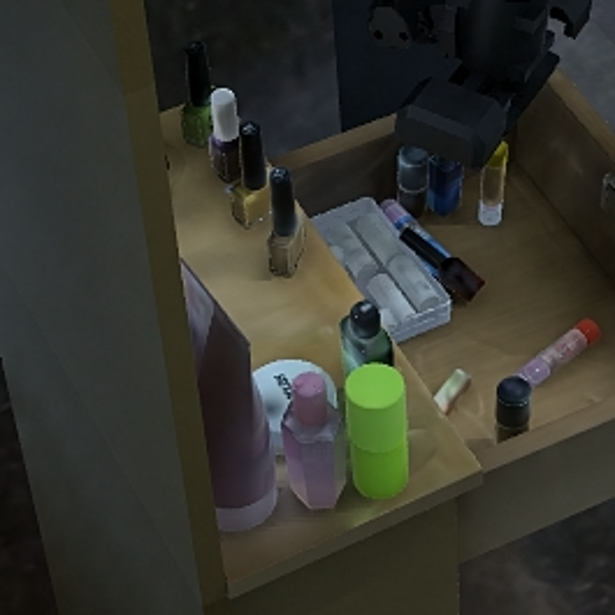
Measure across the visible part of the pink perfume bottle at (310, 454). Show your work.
Real span ~ 3.5 cm
Edge pixels: (286, 454), (345, 454)
Span in pixels = 345 - 286 = 59 px
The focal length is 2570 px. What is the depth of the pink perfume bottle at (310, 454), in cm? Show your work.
Depth = focal length * real span / span in pixels = 2570 * 3.5 / 59 = 152.5 cm
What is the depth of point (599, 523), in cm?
230.5
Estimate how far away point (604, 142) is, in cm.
179.1
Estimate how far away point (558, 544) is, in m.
2.288
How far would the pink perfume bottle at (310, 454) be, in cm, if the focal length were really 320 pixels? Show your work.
Depth = focal length * real span / span in pixels = 320 * 3.5 / 59 = 19.0 cm
